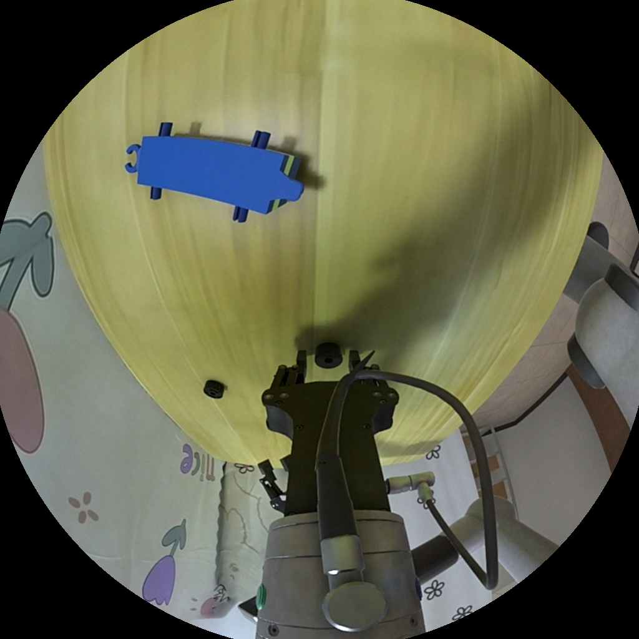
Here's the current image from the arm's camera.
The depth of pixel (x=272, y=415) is 5.2 in.
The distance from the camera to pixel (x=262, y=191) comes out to 3.6 in.
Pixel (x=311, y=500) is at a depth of 2.9 in.
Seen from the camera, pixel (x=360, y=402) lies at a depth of 5.2 in.
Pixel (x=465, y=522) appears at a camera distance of 9.9 in.
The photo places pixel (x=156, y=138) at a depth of 2.8 in.
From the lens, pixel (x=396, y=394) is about 5.5 in away.
